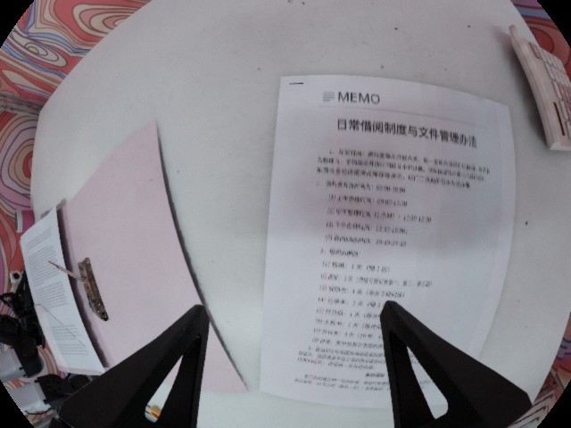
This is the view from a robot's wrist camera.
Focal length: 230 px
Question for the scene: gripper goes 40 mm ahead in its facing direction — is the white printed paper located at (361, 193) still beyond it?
Yes.

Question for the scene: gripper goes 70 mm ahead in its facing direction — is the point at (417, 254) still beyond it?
No.

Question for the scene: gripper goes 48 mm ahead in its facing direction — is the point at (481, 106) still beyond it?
Yes.

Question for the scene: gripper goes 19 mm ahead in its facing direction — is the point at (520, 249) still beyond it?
Yes.

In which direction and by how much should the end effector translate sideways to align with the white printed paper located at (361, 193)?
49 mm to the right.

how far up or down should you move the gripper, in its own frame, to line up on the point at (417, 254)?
10 mm down.

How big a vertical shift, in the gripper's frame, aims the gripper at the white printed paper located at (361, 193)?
25 mm up.

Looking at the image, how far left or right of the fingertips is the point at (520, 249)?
202 mm to the right.

